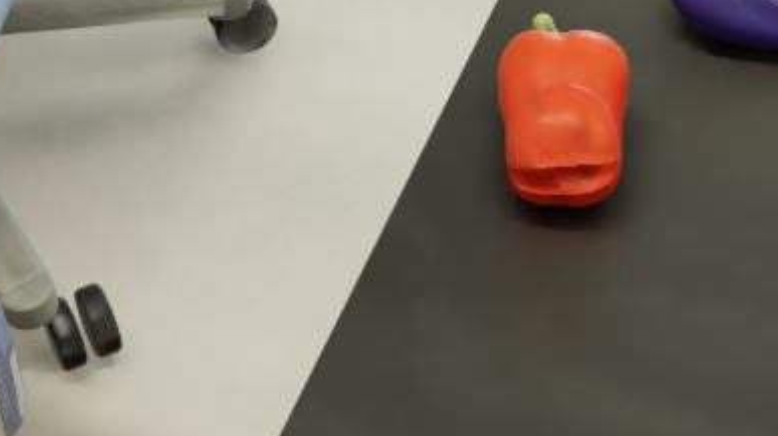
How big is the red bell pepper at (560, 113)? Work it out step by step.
Physical size ≈ 6.2 cm
Opposite edges: (554, 204), (566, 32)
Size in pixels = √((566 - 554)² + (204 - 32)²) = 172 px
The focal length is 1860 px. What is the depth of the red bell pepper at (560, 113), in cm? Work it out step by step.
Distance from the camera = focal length · physical size / size in pixels = 1860 · 6.2 / 172 = 67.0 cm
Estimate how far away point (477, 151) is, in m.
0.696
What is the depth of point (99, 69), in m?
1.771
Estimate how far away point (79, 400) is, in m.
1.495
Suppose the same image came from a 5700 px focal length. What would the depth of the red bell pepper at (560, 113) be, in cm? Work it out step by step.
Distance from the camera = focal length · physical size / size in pixels = 5700 · 6.2 / 172 = 205.5 cm
